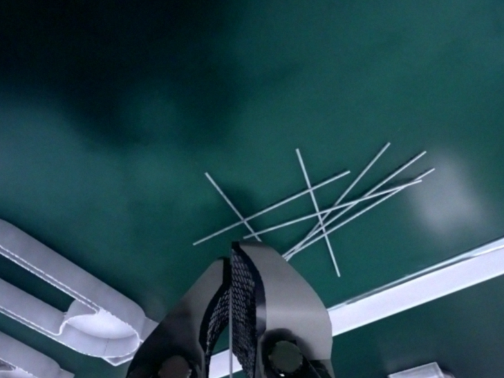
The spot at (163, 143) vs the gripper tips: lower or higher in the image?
Higher.
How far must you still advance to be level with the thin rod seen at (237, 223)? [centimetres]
5.4 cm.
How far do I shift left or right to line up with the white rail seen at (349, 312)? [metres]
0.093 m to the right.
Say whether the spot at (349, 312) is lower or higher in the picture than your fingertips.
Lower.
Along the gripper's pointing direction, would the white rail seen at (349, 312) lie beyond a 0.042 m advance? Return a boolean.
True
